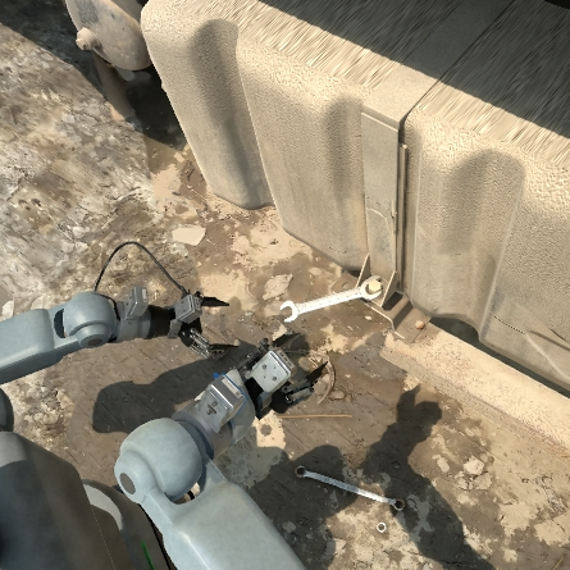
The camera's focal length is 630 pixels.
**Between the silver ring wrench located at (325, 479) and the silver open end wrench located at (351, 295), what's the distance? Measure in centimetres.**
66 centimetres

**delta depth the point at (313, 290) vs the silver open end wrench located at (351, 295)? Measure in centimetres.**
77 centimetres

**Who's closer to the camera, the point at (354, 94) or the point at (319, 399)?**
The point at (354, 94)

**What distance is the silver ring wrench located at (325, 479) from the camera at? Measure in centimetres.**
148 centimetres

